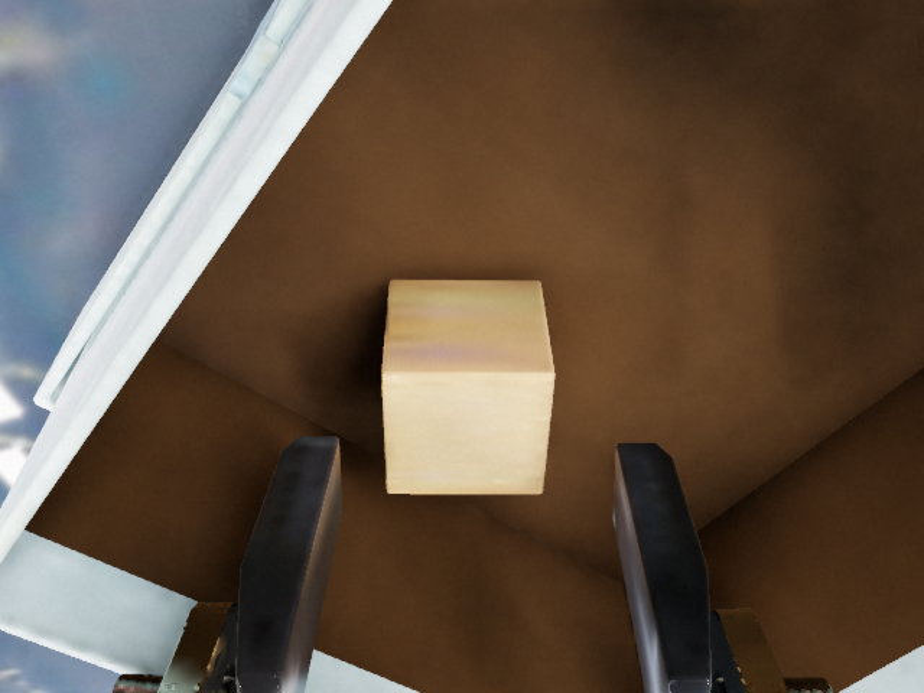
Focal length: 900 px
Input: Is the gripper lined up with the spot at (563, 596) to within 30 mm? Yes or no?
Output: no
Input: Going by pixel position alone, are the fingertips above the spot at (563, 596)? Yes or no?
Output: yes
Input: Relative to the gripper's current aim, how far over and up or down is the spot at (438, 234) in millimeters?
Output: 8 to the left / 35 up
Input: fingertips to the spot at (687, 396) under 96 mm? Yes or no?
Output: yes
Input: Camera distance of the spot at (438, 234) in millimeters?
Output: 169
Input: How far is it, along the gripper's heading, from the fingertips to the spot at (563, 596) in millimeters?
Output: 35
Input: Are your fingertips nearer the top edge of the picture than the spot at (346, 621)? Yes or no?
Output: yes
